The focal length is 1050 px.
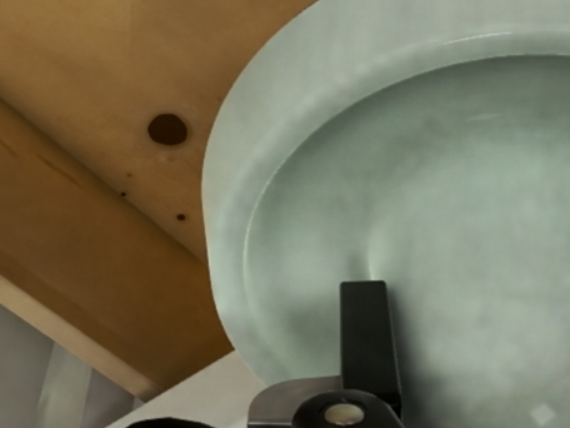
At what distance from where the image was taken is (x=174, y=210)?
1.650ft

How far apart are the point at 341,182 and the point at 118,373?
286 mm

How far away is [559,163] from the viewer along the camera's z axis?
162 mm

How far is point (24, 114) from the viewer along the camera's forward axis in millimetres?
469

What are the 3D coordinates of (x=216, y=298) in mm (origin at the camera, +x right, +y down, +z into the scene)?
(-11, 14, 177)

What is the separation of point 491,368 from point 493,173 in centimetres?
3.5

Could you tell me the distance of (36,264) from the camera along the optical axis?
16.80 inches

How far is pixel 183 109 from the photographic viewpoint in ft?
1.524

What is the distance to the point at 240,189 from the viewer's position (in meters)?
0.161

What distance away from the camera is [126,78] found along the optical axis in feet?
1.492

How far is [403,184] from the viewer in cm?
17.0

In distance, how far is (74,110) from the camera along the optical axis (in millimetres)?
467

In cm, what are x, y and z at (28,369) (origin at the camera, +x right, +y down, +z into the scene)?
(-12.1, 7.3, 50.5)

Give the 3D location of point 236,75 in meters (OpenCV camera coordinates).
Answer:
(-0.021, -0.060, 0.452)
